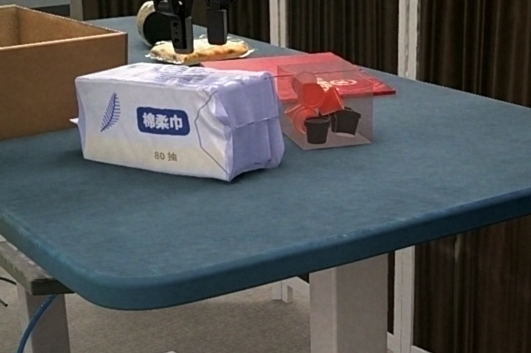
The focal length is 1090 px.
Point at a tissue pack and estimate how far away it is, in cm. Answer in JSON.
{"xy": [245, 114], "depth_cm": 113.8}
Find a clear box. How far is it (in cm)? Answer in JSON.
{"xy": [339, 99], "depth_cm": 124.5}
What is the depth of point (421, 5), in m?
2.03
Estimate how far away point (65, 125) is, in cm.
137.3
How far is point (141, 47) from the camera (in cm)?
192.6
